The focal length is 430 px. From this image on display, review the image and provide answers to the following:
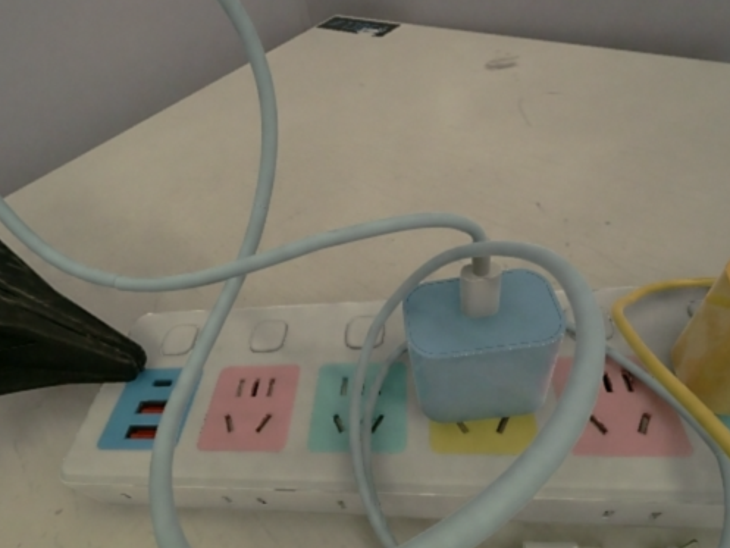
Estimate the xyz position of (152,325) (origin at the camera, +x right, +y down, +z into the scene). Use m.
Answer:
(-0.099, 0.024, 0.198)

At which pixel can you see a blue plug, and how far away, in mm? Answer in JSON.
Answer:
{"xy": [464, 331], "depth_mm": 115}

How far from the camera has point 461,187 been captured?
0.899 feet

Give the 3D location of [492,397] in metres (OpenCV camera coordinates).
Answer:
(0.039, 0.037, 0.128)

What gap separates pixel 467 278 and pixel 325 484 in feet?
0.273

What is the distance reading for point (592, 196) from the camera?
0.811 ft

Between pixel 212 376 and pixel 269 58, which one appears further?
pixel 269 58

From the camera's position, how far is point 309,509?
0.153 metres

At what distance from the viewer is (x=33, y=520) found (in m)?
0.177

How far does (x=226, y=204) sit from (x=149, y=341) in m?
0.142

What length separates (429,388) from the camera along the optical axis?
0.125m

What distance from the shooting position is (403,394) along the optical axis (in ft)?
0.499

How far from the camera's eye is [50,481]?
0.616ft

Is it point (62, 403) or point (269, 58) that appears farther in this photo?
point (269, 58)

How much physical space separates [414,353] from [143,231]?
0.861ft

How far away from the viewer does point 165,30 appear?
1.613 feet

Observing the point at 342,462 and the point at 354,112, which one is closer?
the point at 342,462

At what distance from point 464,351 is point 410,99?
30.5cm
